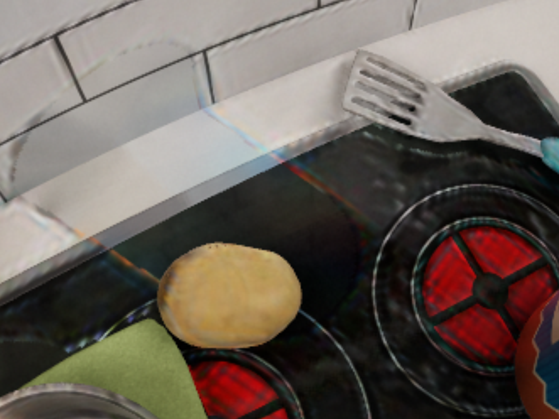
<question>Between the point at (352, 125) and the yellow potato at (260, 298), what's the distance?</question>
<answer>9.5 cm</answer>
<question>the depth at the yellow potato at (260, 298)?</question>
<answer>18.9 cm</answer>
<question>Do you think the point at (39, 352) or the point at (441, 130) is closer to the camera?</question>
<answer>the point at (39, 352)</answer>
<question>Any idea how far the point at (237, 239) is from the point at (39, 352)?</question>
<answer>8.7 cm</answer>
